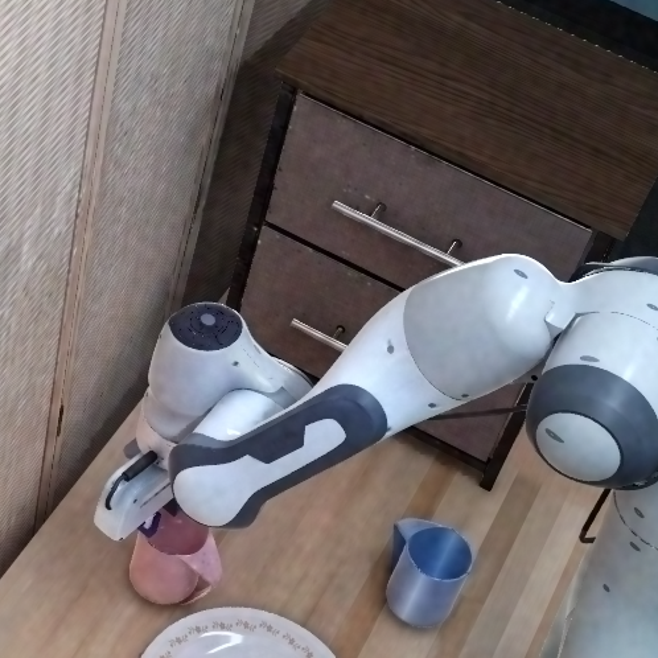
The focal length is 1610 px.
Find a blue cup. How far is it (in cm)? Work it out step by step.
Pixel: (414, 584)
Edge pixels: (423, 627), (435, 523)
Size in the image = √((435 − 423)² + (627 − 523)²) = 105 px
True size ≈ 12.3 cm
Distance from the camera = focal length × true size / size in the image = 1610 × 12.3 / 105 = 188.6 cm
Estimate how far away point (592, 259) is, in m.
1.77
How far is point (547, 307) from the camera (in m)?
1.29
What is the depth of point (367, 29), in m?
1.90
